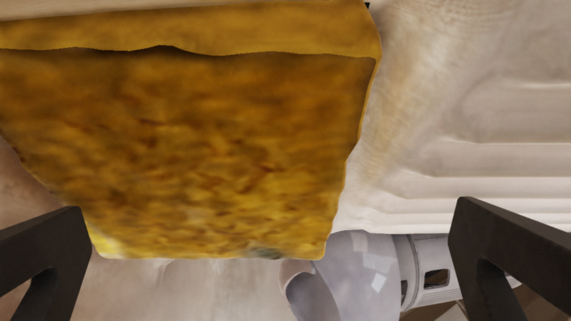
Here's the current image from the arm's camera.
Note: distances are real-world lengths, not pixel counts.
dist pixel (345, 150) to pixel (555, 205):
9.5 centimeters
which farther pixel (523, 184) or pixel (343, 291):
Pixel (343, 291)
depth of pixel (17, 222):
11.6 centimeters
